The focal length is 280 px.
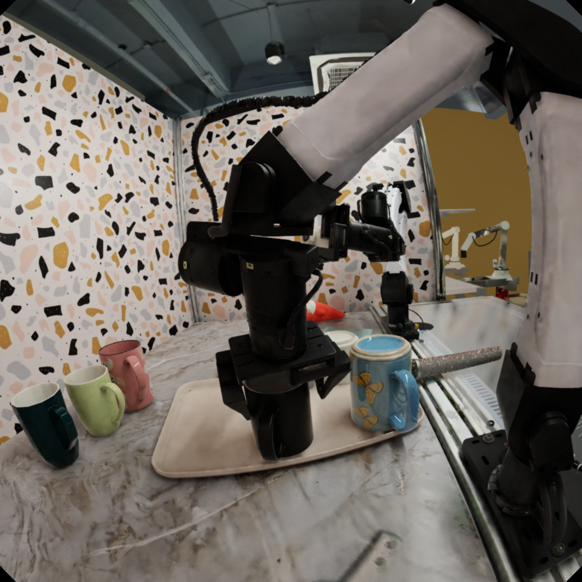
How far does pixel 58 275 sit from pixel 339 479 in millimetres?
698

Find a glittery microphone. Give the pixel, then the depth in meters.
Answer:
(444, 366), 0.432 meters

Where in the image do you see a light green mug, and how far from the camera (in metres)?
(83, 388), 0.310 metres

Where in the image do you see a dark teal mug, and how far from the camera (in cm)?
[39,420], 21.9 cm

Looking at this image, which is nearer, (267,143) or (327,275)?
(267,143)

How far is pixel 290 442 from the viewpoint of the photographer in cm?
29.8

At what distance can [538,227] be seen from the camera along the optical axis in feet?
0.432

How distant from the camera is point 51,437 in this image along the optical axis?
0.751 feet

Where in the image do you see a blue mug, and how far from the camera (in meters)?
[384,406], 0.317 meters

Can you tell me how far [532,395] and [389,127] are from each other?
0.213 meters

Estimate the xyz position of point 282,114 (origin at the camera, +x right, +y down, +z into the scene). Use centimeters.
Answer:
(-3.7, -76.7, 102.9)

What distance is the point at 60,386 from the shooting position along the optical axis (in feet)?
1.492

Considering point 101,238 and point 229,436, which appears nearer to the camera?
point 229,436

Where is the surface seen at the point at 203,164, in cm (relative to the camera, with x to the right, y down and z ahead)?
(-38.3, -55.3, 108.1)

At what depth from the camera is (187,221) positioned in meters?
1.118

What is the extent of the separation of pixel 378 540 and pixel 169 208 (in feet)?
3.862

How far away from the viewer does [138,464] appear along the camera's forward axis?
0.283 m

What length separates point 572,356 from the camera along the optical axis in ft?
0.362

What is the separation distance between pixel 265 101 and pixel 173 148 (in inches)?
43.22

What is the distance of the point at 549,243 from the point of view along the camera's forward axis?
0.392 feet

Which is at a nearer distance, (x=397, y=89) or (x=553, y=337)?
(x=553, y=337)
